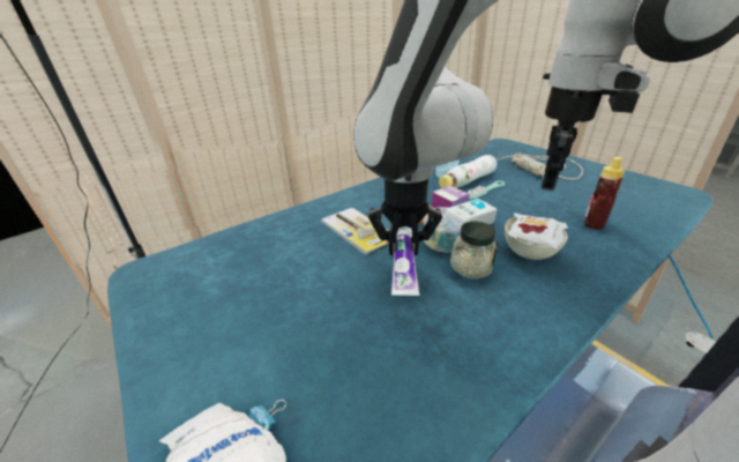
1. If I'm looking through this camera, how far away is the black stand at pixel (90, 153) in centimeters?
The camera is 84 cm from the black stand at pixel (90, 153).
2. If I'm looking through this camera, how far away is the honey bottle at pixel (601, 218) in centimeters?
The camera is 75 cm from the honey bottle at pixel (601, 218).
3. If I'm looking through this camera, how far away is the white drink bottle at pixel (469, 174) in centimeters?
The camera is 95 cm from the white drink bottle at pixel (469, 174).
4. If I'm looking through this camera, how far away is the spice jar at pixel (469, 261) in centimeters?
The camera is 60 cm from the spice jar at pixel (469, 261).
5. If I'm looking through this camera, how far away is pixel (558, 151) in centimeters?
The camera is 52 cm from pixel (558, 151).
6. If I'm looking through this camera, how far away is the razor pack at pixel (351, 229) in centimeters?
The camera is 78 cm from the razor pack at pixel (351, 229).
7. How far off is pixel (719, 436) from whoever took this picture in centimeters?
I'd estimate 23 cm.
